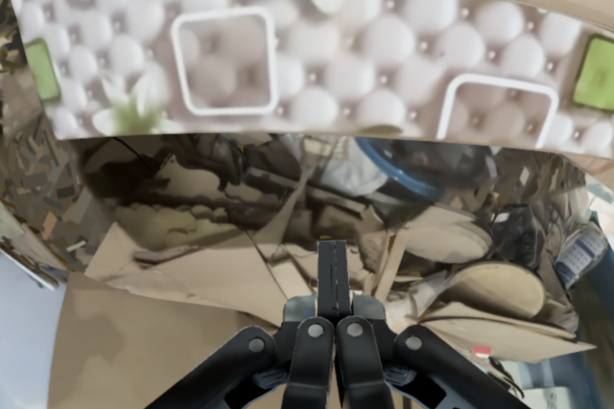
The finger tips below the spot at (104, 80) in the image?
yes

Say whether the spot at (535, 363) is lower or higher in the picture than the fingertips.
lower

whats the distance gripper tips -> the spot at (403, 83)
158 millimetres

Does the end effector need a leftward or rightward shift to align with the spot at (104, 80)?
left

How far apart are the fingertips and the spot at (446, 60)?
173 millimetres

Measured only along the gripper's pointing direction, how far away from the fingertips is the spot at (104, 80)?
161 millimetres

